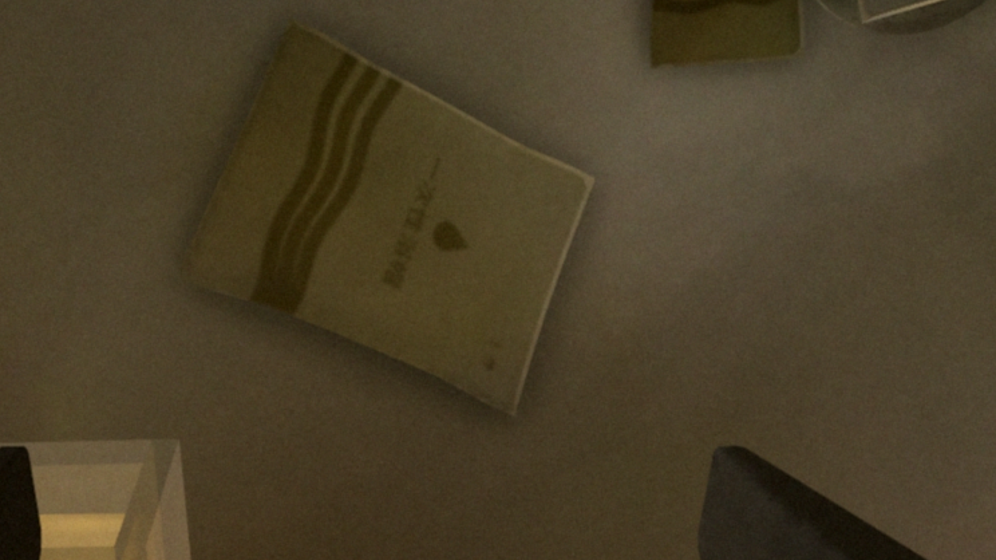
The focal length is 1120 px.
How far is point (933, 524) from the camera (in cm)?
25.2
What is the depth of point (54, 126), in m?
0.263
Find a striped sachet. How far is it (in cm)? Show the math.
Location: (449, 220)
Endpoints: (234, 146), (555, 284)
Apparent span = √((555 − 234)² + (284 − 146)²) = 349 px
Actual span ≈ 9.6 cm
Distance from the camera = focal length × actual span ÷ apparent span = 1120 × 9.6 ÷ 349 = 30.8 cm
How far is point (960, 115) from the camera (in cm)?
32.2
